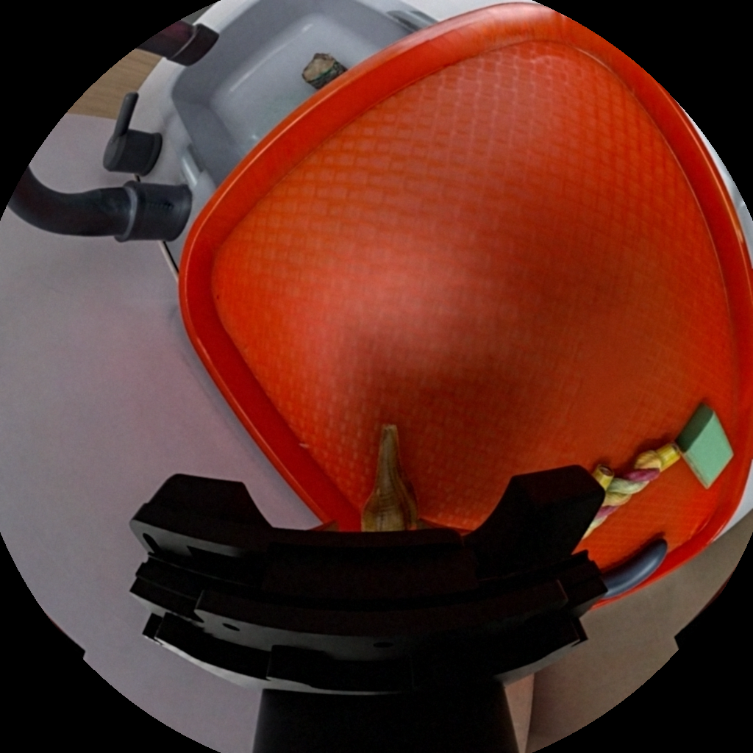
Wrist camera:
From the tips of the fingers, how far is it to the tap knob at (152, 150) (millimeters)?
Approx. 317 mm.

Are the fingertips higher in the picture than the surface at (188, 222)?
No.

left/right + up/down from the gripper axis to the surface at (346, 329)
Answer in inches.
Left: 0.5 in, up: 4.1 in.

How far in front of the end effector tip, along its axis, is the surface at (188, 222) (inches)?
Approx. 2.4 in.

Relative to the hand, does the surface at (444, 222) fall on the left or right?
Right.

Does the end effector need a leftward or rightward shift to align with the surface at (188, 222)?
Left.

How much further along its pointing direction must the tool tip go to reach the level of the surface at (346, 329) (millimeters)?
Approx. 21 mm.

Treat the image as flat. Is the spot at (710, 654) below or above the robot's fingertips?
Below.

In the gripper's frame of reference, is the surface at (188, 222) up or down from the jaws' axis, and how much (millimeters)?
Up: 179 mm.

